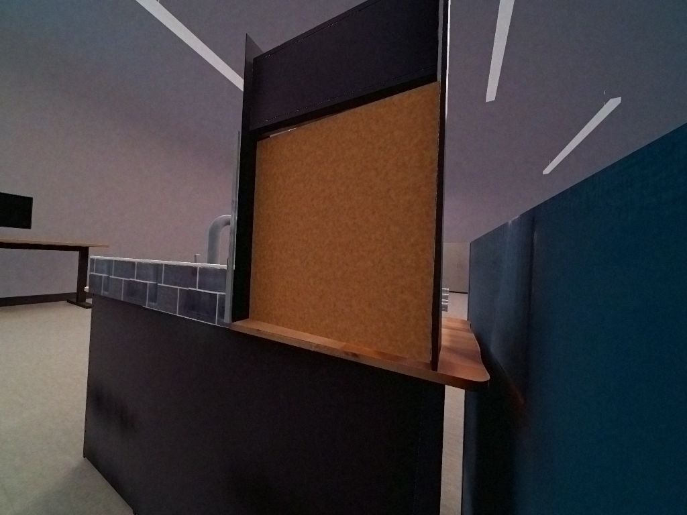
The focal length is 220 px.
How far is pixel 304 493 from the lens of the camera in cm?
33.2

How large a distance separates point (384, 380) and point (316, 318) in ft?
0.428

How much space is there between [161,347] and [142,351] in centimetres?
9.0

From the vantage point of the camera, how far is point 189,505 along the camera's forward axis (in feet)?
1.481

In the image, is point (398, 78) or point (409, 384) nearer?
point (409, 384)

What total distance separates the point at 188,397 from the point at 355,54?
70.0 centimetres

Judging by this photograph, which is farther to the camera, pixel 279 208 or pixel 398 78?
pixel 279 208

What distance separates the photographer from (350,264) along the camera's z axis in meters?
0.321

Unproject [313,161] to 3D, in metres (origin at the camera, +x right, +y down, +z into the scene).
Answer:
(-0.049, -0.158, 0.361)

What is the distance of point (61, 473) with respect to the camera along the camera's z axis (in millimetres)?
643

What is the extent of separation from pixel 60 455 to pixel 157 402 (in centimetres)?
58.1

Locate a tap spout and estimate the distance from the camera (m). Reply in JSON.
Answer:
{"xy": [212, 245], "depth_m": 0.531}

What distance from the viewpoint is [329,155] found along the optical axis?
1.135 feet

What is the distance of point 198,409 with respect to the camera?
17.65 inches

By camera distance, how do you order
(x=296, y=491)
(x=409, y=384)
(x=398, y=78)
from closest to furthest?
(x=409, y=384), (x=398, y=78), (x=296, y=491)

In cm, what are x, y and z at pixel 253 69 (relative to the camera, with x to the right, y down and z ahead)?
(-16.8, -35.4, 41.3)

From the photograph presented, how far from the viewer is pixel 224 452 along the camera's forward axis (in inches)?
16.19

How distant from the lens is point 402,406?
0.896 ft
